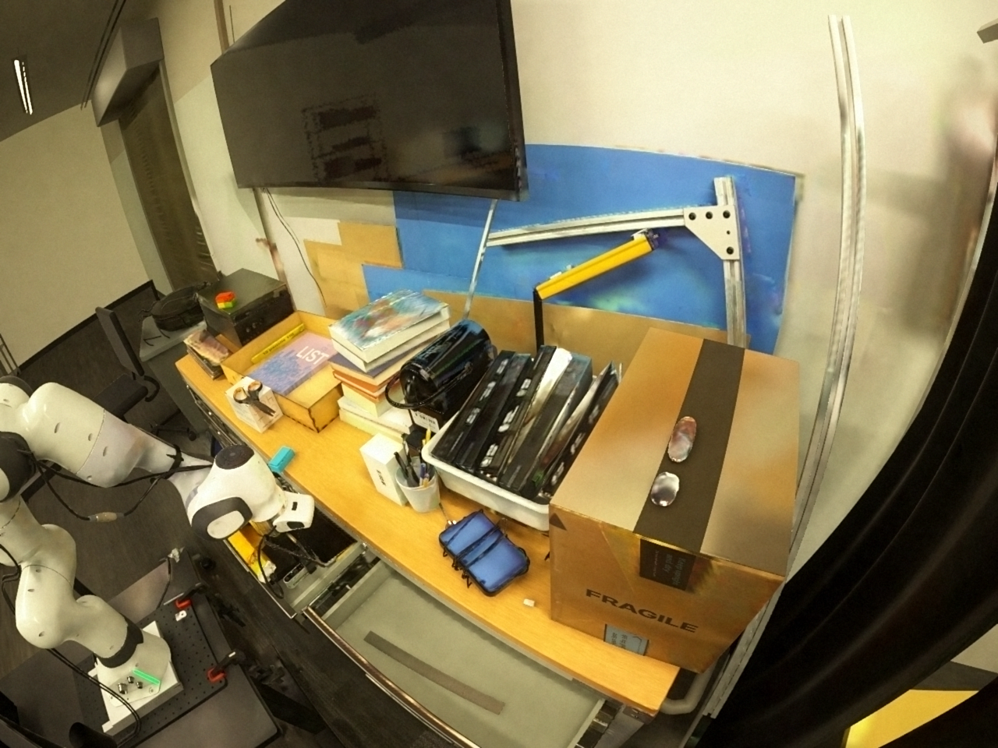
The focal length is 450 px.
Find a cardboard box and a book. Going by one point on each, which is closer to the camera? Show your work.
Cardboard box: pixel (693, 545), depth: about 38.8 cm
Book: pixel (395, 307), depth: about 102.2 cm
Comparison: 38.8 < 102.2
Closer: cardboard box
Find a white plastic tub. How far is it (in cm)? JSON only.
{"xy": [483, 495], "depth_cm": 74.3}
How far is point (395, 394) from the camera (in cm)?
101.0
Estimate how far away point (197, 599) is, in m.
0.853
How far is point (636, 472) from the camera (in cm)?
47.4
